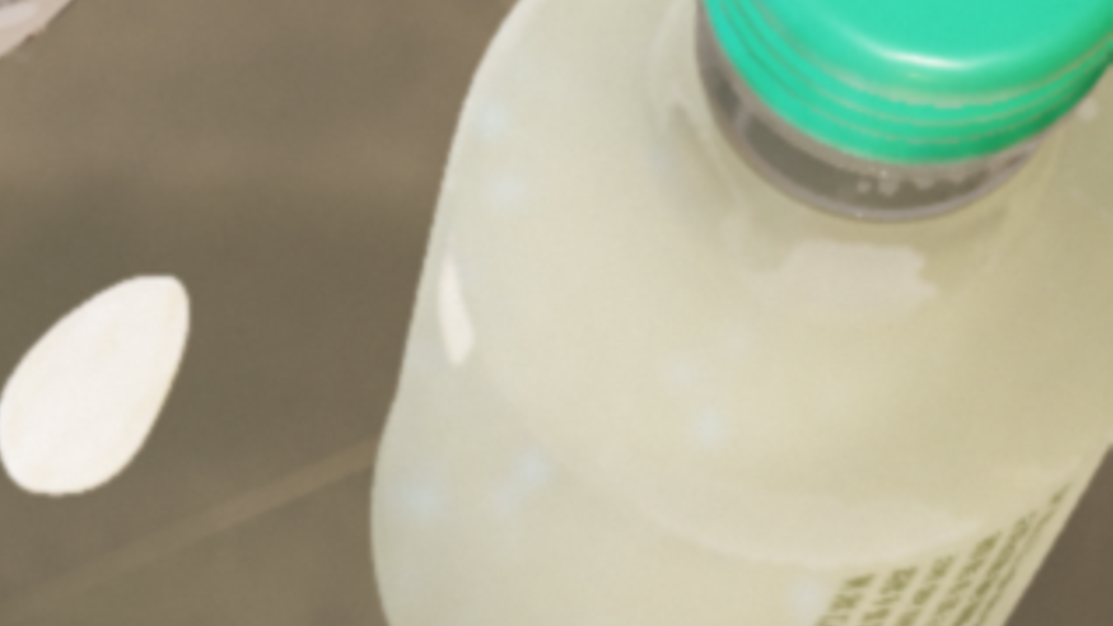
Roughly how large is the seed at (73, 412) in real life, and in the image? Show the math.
Real size ~ 2.0 cm
Opposite edges: (24, 487), (165, 276)
Size in the image = sqrt((165 - 24)**2 + (487 - 276)**2) = 254 px
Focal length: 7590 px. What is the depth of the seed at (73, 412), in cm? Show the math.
Distance = focal length * real size / size in the image = 7590 * 2.0 / 254 = 59.8 cm
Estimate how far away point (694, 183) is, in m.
0.470
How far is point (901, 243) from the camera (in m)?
0.463
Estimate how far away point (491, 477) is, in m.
0.512
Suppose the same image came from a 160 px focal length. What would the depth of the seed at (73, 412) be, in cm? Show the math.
Distance = focal length * real size / size in the image = 160 * 2.0 / 254 = 1.3 cm
